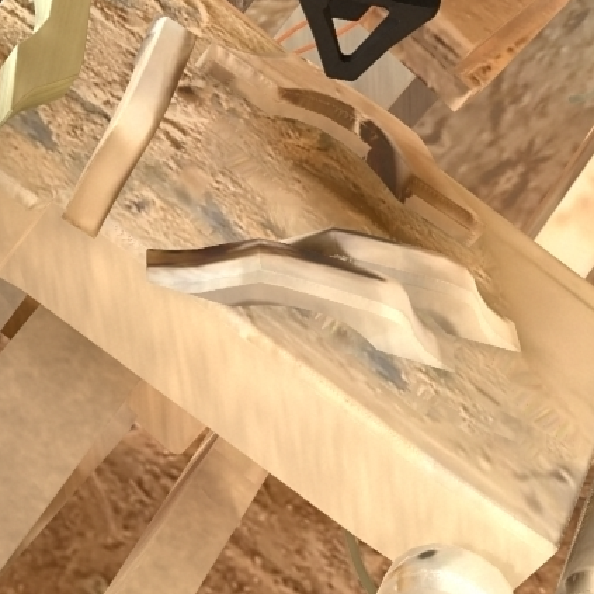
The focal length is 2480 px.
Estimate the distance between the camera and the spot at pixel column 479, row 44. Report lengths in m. 1.98 m
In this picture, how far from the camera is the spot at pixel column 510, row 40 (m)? 2.05 m
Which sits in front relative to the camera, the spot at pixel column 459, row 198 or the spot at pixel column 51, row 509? the spot at pixel column 459, row 198
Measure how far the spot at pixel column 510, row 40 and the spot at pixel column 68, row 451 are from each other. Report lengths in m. 0.75 m
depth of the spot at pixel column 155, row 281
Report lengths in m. 1.24 m
